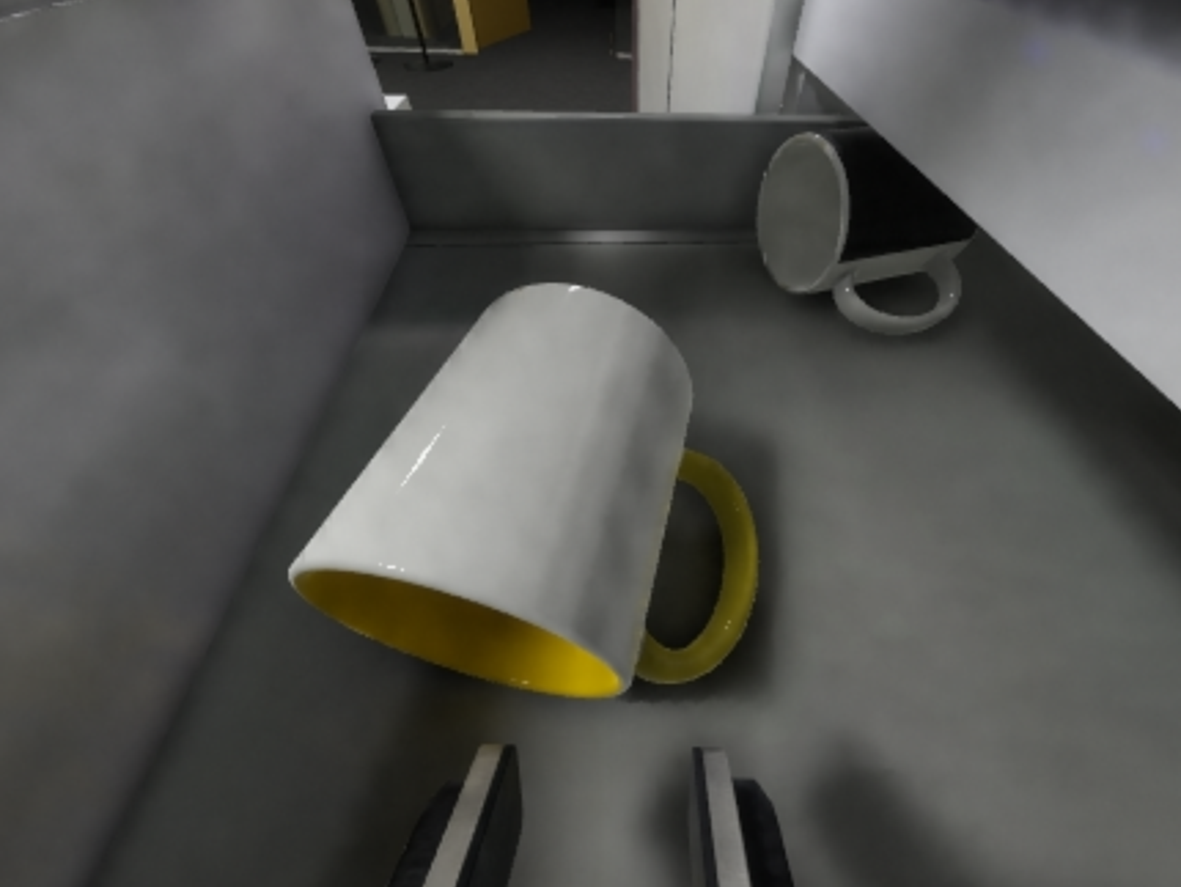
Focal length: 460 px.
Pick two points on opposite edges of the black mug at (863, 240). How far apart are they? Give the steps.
Actual size ≈ 13.1 cm
Endpoints: (772, 157), (945, 315)
Size in pixels = √((945 − 772)² + (315 − 157)²) = 234 px
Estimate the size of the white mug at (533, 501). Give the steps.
Actual size ≈ 10.8 cm
Endpoints: (411, 409), (730, 651)
Size in pixels = √((730 − 411)² + (651 − 409)²) = 400 px
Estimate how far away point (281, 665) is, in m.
0.14
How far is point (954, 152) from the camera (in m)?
0.16
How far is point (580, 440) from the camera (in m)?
0.11
